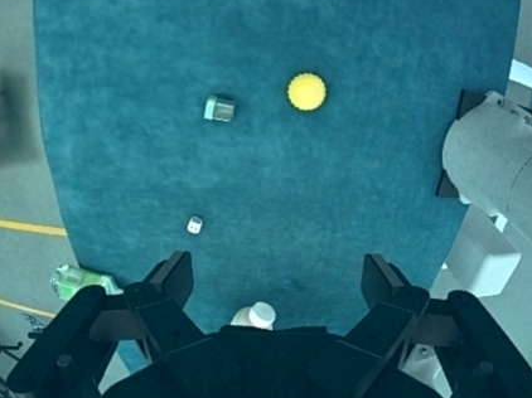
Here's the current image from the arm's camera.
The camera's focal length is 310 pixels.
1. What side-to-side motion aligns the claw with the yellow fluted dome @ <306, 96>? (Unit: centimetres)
Right by 3.2 cm
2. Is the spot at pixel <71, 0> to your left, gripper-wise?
Yep
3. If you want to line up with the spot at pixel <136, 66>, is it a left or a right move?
Left
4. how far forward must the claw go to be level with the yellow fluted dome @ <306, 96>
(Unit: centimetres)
About 22.2 cm
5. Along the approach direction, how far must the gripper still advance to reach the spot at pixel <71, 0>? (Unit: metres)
About 0.186 m
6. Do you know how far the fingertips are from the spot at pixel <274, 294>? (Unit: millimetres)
About 403 mm
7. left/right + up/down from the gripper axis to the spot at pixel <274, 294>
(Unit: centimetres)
Left by 1.0 cm / down by 21.5 cm
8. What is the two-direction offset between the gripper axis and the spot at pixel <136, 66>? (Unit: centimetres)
Left by 18.1 cm / up by 16.0 cm
